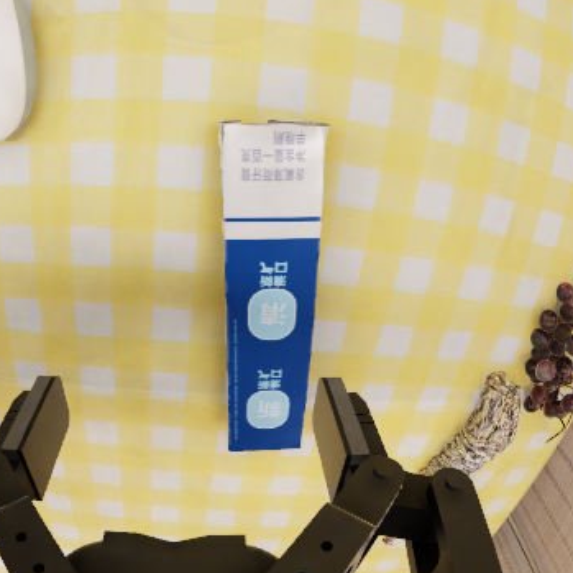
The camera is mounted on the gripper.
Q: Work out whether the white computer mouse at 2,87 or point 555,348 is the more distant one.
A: point 555,348
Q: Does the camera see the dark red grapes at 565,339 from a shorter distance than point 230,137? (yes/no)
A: No.
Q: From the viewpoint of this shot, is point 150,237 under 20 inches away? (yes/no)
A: Yes.
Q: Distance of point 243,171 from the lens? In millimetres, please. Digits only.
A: 218
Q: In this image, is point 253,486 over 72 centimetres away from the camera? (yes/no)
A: No.
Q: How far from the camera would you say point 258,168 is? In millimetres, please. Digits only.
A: 218
